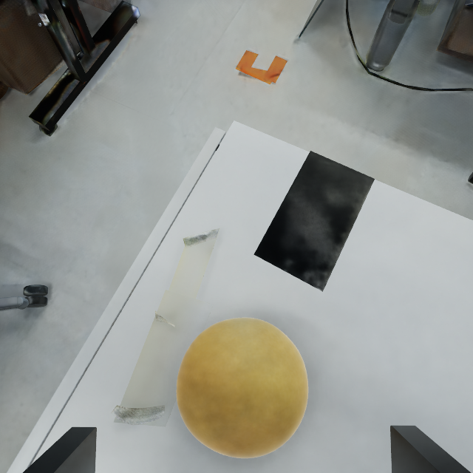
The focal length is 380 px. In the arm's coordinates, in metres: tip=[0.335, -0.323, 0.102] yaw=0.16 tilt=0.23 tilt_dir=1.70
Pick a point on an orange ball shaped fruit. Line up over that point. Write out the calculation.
Orange ball shaped fruit: pixel (238, 396)
Where the gripper would land: (240, 426)
Error right in the picture ≈ -0.001 m
Error up in the picture ≈ 0.011 m
Picture right, in the arm's axes = (cos(yaw), sin(yaw)) = (cos(0.16), sin(0.16)) = (0.987, 0.159)
Picture up, in the arm's axes = (-sin(yaw), cos(yaw)) = (-0.159, 0.987)
Move = error right · picture right + error up · picture up = -0.001 · (0.987, 0.159) + 0.011 · (-0.159, 0.987) = (-0.003, 0.011) m
Goal = tip + move = (0.335, -0.323) + (-0.003, 0.011) = (0.332, -0.312) m
Length of the move = √((-0.003)² + 0.011²) = 0.011 m
Lined up to begin with (within 0.02 m)? 0.011 < 0.02, so yes
